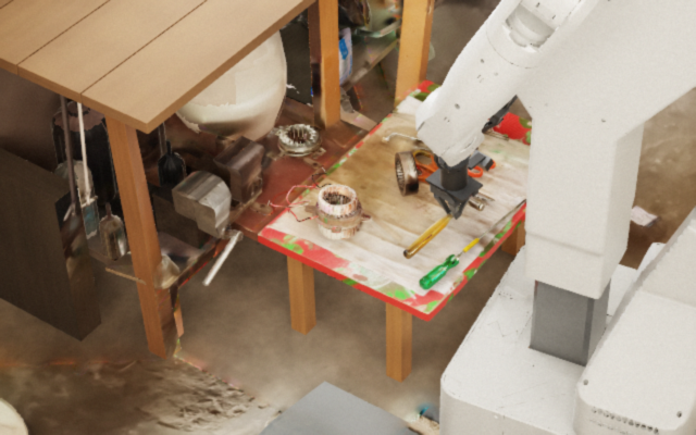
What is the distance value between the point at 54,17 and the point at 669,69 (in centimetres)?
127.0

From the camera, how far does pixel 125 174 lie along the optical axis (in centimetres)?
314.3

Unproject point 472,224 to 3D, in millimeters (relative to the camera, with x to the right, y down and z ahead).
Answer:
(265, 15, 3353)

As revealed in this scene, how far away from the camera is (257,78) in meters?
3.552

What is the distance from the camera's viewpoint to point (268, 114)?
3.632 metres

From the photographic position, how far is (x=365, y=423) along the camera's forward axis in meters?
3.354

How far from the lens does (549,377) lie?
3.106m

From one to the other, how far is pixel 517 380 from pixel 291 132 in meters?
0.920

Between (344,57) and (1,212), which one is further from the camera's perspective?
(344,57)

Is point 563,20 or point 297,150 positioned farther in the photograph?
point 297,150

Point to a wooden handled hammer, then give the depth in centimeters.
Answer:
(444, 220), 330.4 centimeters

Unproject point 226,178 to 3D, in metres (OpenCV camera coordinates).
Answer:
(-0.268, -0.085, 3.472)

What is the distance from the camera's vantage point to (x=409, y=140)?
357.1cm

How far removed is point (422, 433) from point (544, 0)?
4.106 feet

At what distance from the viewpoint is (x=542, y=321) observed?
310.7cm

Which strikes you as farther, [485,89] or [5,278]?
[5,278]

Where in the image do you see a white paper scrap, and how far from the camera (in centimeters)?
(639, 218), 383.0 centimeters

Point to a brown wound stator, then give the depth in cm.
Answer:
[340,224], 328.3 cm

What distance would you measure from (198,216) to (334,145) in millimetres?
486

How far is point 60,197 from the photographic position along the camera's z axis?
329.7cm

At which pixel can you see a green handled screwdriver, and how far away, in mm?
(435,275), 3203 mm
